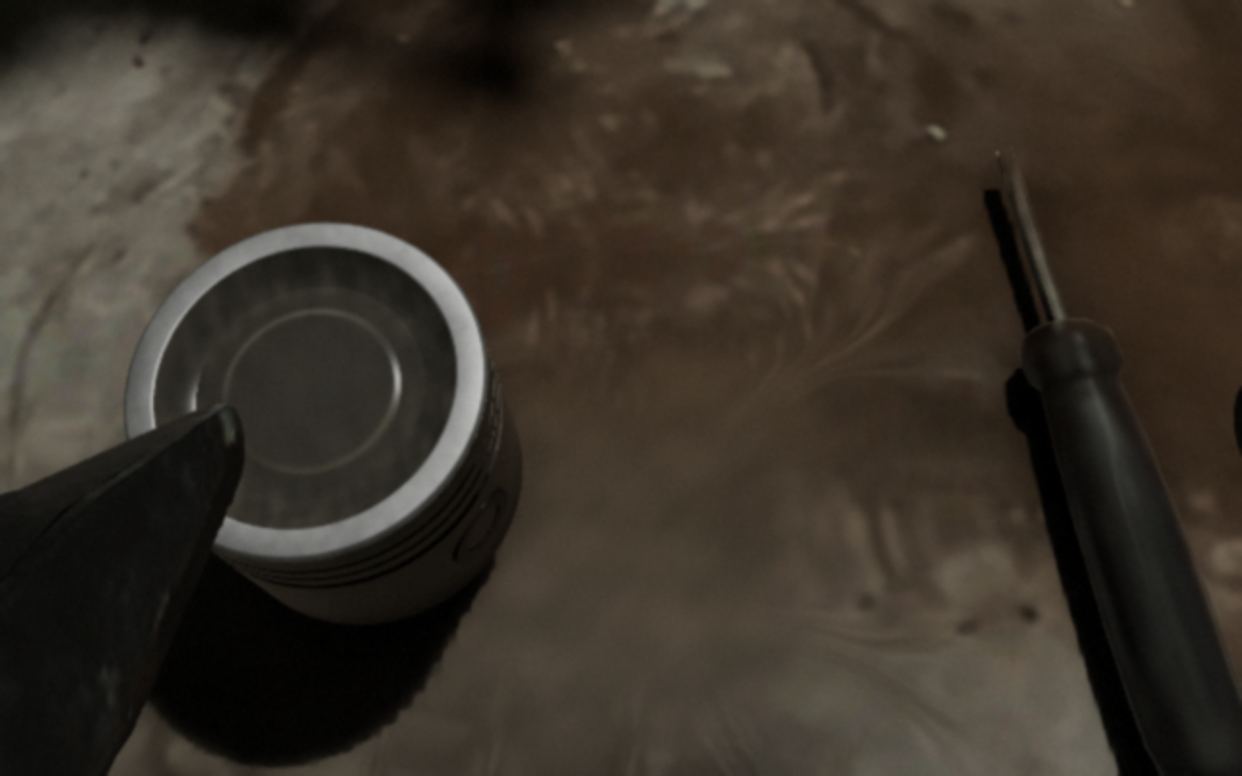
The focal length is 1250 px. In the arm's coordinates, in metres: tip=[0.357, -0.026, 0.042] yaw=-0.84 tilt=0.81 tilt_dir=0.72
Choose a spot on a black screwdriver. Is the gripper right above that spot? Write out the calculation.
Black screwdriver: pixel (1124, 553)
Spot straight below the gripper: (705, 597)
Offset right in the image: about 0.075 m
Offset up in the image: about 0.003 m
Image right, in the arm's axes = (cos(yaw), sin(yaw)) = (cos(-0.84), sin(-0.84)) = (0.667, -0.745)
Image up, in the arm's axes = (-sin(yaw), cos(yaw)) = (0.745, 0.667)
Move = offset right * image right + offset up * image up = 0.075 * (0.667, -0.745) + 0.003 * (0.745, 0.667) = (0.052, -0.054) m
Goal = tip + move = (0.357, -0.026) + (0.052, -0.054) = (0.409, -0.080) m
Length of the move = sqrt(0.052^2 + (-0.054)^2) = 0.075 m
Lined up (within 0.02 m)? 0.075 >= 0.02, so no
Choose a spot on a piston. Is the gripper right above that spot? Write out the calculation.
Piston: pixel (371, 482)
Spot straight below the gripper: (705, 597)
Offset right in the image: about -0.055 m
Offset up in the image: about 0.009 m
Image right, in the arm's axes = (cos(yaw), sin(yaw)) = (cos(-0.84), sin(-0.84)) = (0.667, -0.745)
Image up, in the arm's axes = (-sin(yaw), cos(yaw)) = (0.745, 0.667)
Move = offset right * image right + offset up * image up = -0.055 * (0.667, -0.745) + 0.009 * (0.745, 0.667) = (-0.030, 0.047) m
Goal = tip + move = (0.357, -0.026) + (-0.030, 0.047) = (0.327, 0.021) m
Length of the move = sqrt((-0.030)^2 + 0.047^2) = 0.056 m
Lined up (within 0.02 m)? 0.056 >= 0.02, so no
